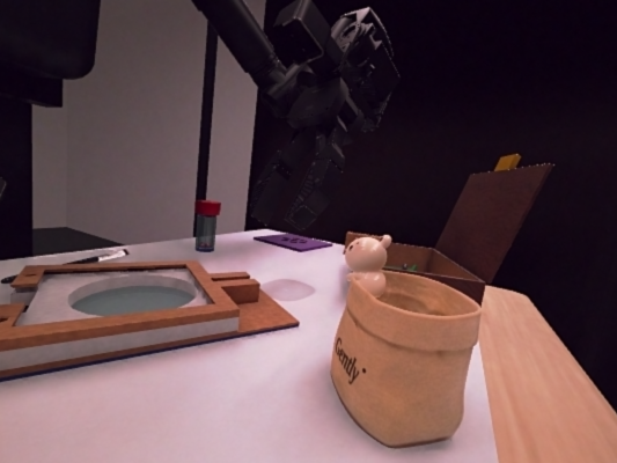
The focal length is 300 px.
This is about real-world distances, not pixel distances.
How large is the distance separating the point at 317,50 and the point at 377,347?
0.32 metres

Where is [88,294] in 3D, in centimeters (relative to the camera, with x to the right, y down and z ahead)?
(-19.4, 5.6, 27.2)

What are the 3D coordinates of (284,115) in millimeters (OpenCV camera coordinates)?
(-54, -271, 700)

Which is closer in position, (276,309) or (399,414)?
(399,414)

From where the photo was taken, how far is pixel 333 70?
34.4 centimetres

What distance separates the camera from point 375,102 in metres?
0.43

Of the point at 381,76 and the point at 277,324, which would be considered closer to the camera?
the point at 277,324

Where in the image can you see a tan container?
(417, 320)

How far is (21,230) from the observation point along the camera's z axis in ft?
1.80

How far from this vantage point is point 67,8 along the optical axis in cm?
40.3

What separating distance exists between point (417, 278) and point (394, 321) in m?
0.07

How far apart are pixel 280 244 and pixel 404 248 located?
240 mm

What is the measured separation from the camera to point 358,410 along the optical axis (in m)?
0.16

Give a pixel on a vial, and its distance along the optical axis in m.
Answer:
(210, 226), 0.491 m

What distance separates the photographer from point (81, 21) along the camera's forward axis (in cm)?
41.9

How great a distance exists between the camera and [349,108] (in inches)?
13.72

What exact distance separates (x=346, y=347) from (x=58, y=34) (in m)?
0.53

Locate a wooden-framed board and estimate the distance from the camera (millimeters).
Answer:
(42, 342), 175 millimeters

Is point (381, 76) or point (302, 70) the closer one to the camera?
point (381, 76)

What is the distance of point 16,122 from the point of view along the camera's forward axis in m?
0.52
